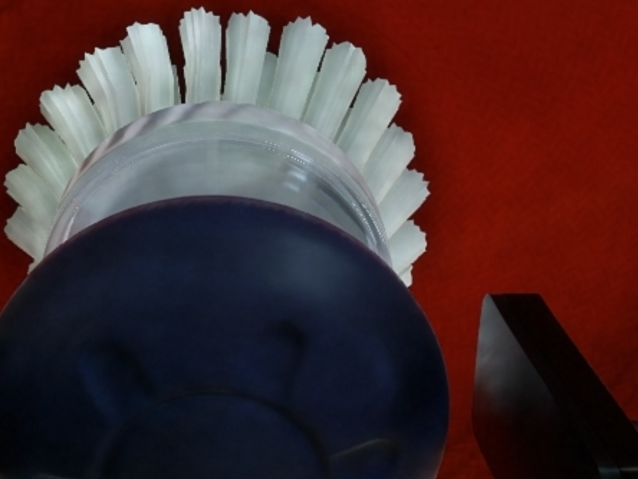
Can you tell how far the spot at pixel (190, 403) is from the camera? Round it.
0.12 m
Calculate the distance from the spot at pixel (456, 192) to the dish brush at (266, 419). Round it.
0.09 m
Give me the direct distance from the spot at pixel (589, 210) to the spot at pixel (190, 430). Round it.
0.11 m
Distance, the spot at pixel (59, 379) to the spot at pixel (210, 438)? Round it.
0.02 m
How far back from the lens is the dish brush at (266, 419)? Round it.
0.12 m
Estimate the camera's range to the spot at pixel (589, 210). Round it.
0.20 m
